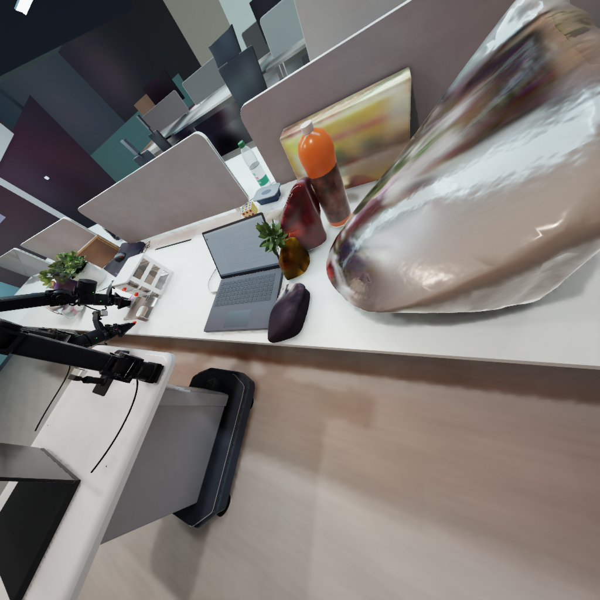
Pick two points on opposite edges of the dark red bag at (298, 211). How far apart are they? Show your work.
Actual span ≈ 20.0 cm
Edge pixels: (292, 187), (308, 250)
Apparent span = sqrt((308 - 292)^2 + (250 - 187)^2) = 65 px
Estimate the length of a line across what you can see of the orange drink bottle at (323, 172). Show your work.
Actual span ≈ 8.6 cm
Edge pixels: (308, 177), (339, 169)
Apparent span = sqrt((339 - 308)^2 + (177 - 169)^2) = 32 px
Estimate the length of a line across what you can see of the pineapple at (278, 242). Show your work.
Actual span ≈ 20.1 cm
Edge pixels: (262, 223), (303, 272)
Apparent span = sqrt((303 - 262)^2 + (272 - 223)^2) = 64 px
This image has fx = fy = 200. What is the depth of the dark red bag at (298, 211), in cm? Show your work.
Depth = focal length * actual span / apparent span = 200 * 20.0 / 65 = 61.5 cm
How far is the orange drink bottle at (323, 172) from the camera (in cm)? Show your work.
Depth = focal length * actual span / apparent span = 200 * 8.6 / 32 = 53.8 cm
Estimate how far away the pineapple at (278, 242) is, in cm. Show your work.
Depth = focal length * actual span / apparent span = 200 * 20.1 / 64 = 62.8 cm
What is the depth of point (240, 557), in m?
0.979
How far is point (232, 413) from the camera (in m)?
1.203
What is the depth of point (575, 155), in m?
0.221
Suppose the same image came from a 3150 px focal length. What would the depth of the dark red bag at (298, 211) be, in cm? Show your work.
Depth = focal length * actual span / apparent span = 3150 * 20.0 / 65 = 969.2 cm
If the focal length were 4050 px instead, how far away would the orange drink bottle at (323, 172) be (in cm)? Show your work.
Depth = focal length * actual span / apparent span = 4050 * 8.6 / 32 = 1088.4 cm
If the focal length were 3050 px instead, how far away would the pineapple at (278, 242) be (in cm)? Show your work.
Depth = focal length * actual span / apparent span = 3050 * 20.1 / 64 = 957.9 cm
